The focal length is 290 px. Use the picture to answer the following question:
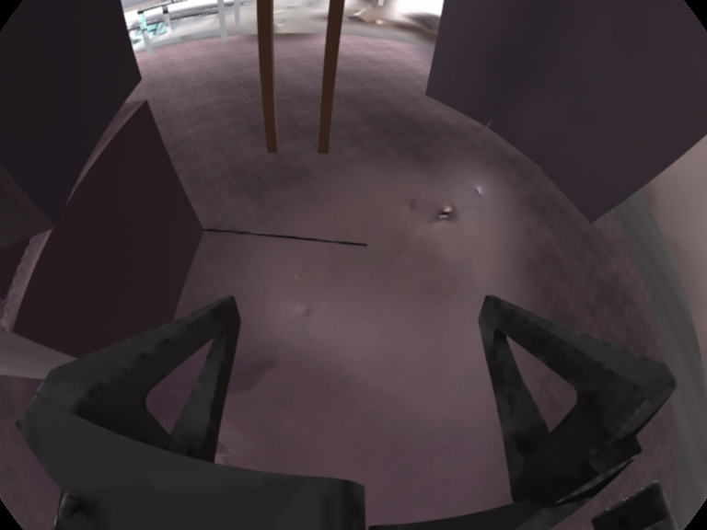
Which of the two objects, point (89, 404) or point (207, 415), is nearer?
point (89, 404)

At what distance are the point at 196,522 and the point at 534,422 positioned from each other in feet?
0.334

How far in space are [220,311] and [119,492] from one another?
0.243ft

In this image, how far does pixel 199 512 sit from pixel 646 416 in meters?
0.092

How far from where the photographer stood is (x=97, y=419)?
0.036m

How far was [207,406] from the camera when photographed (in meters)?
0.083

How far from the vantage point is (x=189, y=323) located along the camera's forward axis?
0.075 meters

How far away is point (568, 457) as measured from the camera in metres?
0.049

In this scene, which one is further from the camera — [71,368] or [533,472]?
[533,472]

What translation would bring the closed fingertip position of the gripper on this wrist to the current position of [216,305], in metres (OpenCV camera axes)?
(-0.050, -0.003, -0.019)

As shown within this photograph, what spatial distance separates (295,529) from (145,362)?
0.053 meters

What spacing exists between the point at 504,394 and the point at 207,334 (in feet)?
0.339

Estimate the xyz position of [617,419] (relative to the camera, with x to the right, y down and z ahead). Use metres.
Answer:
(0.056, 0.033, 0.037)

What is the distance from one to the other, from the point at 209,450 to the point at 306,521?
0.076 m

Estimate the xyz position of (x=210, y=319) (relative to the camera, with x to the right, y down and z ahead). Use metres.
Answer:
(-0.047, 0.018, 0.087)

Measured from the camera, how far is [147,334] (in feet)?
0.210

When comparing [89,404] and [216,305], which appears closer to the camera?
[89,404]

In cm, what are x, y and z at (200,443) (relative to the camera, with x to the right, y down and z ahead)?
(-5.1, 5.9, 7.5)

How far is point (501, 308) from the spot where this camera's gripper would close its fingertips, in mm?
52

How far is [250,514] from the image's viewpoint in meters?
0.025

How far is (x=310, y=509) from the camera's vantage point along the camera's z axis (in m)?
0.026

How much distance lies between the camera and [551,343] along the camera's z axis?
0.065 metres

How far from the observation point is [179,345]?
6.8 centimetres

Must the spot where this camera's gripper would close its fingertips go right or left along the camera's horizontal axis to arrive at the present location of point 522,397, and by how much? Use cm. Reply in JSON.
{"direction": "right", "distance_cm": 5.7}
